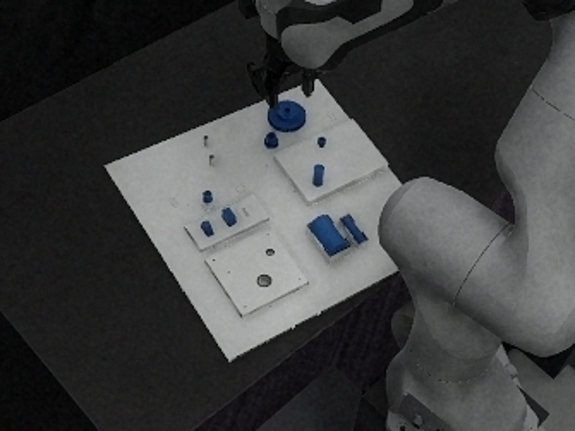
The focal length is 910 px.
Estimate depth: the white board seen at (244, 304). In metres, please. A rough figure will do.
1.3
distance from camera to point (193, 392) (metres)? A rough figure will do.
1.3
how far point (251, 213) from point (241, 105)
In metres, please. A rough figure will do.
0.2
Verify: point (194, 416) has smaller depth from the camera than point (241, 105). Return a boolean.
True
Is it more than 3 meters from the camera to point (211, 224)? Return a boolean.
False
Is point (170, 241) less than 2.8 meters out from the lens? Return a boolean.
True
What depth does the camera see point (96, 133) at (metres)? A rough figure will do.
1.5
